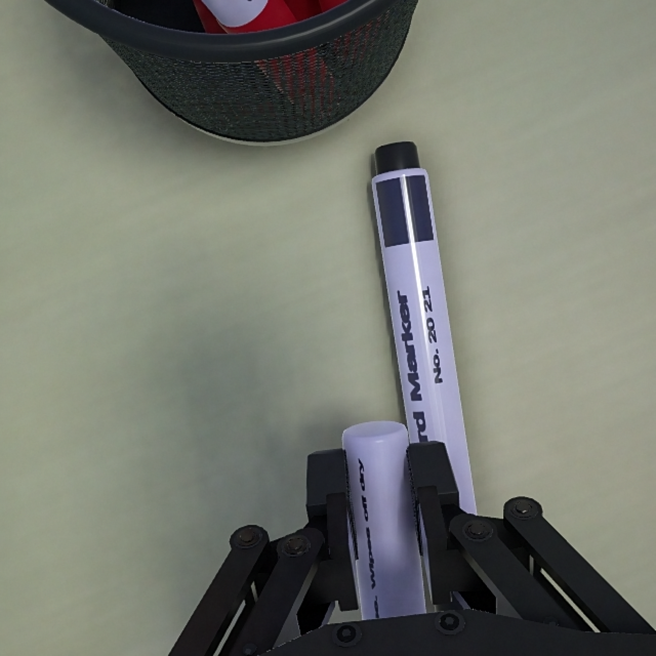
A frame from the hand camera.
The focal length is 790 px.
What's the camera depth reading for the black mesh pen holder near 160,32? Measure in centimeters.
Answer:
about 12.5 centimeters
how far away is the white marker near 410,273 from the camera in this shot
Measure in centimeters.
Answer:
about 21.3 centimeters
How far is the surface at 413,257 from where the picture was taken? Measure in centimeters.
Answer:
about 21.3 centimeters
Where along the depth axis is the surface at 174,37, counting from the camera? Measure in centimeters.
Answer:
about 12.5 centimeters
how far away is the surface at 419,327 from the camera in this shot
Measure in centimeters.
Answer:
about 21.4 centimeters
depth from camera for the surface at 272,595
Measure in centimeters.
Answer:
about 13.8 centimeters
